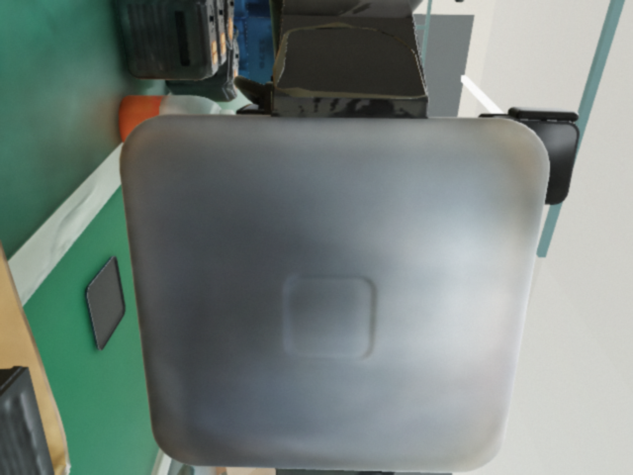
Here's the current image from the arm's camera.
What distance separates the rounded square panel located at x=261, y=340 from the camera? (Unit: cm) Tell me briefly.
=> The rounded square panel located at x=261, y=340 lies at roughly 10 cm from the camera.
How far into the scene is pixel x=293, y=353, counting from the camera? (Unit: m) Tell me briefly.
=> The z-distance from the camera to pixel x=293, y=353 is 0.10 m.
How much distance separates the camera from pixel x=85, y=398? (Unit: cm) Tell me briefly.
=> Pixel x=85, y=398 lies at roughly 47 cm from the camera.
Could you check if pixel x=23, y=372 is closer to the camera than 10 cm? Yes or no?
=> Yes
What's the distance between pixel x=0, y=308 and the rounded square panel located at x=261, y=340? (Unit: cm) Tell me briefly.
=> Pixel x=0, y=308 and the rounded square panel located at x=261, y=340 sit about 21 cm from each other.
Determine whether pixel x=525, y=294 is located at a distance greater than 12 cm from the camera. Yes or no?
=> No
